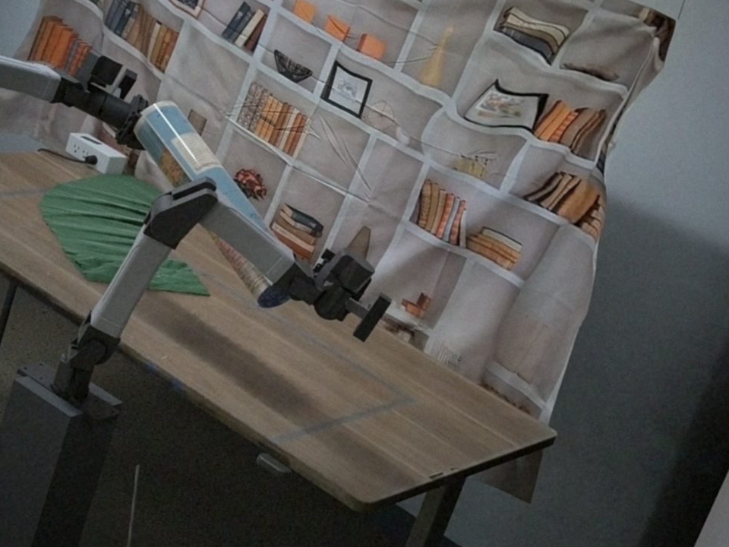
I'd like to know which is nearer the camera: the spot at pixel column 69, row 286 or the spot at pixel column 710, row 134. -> the spot at pixel column 69, row 286
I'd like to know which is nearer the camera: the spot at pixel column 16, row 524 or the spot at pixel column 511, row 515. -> the spot at pixel column 16, row 524
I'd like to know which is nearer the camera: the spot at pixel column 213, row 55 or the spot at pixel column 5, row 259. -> the spot at pixel column 5, row 259
